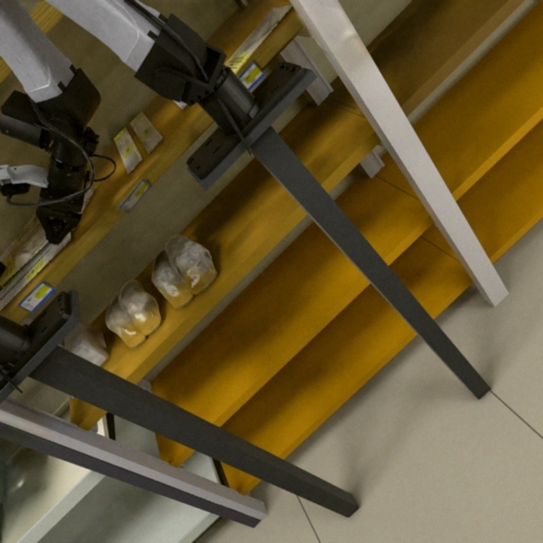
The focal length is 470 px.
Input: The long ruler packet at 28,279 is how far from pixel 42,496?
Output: Roughly 62.3 centimeters in a straight line.
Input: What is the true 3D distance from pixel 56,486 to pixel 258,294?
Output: approx 69.7 centimeters
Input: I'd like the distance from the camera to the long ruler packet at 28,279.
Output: That's 87.3 centimeters.
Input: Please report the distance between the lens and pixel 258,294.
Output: Estimated at 134.9 centimeters.
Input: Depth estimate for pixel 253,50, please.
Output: It's about 80.2 centimeters away.
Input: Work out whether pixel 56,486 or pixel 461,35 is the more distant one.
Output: Pixel 56,486 is deeper.
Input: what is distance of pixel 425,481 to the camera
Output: That's 118.0 centimeters.
